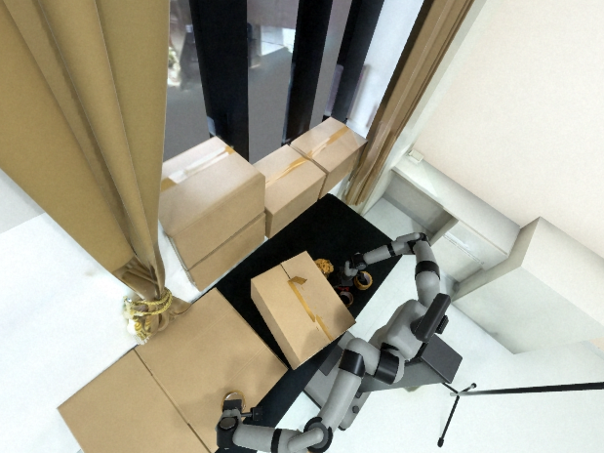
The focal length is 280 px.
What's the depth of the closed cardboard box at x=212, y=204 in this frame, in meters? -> 1.03 meters
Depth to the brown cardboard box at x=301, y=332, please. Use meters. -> 1.17 meters
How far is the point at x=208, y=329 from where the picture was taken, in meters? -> 1.35 meters
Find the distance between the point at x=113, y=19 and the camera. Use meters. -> 0.41 meters
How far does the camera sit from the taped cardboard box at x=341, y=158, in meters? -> 1.62 meters
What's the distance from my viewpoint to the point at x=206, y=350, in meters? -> 1.30 meters
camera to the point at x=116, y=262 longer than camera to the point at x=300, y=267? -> no
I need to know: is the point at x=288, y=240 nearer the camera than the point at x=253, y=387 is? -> no
